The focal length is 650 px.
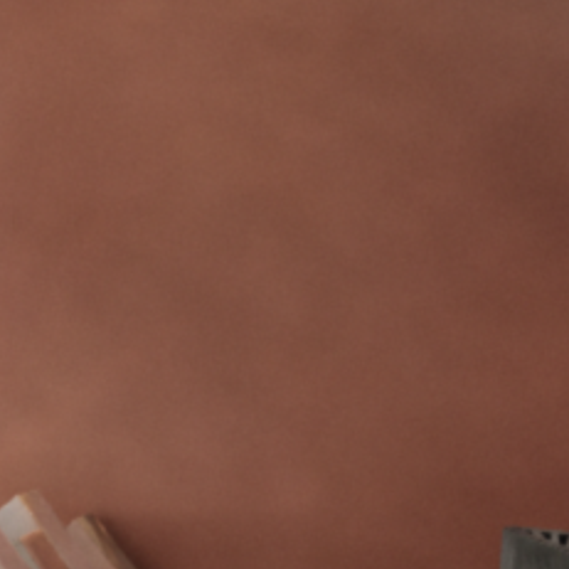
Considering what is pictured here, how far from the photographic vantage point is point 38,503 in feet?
0.586

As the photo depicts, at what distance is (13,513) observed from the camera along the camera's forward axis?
0.558 feet

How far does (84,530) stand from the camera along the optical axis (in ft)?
0.648

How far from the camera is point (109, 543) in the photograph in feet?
0.676
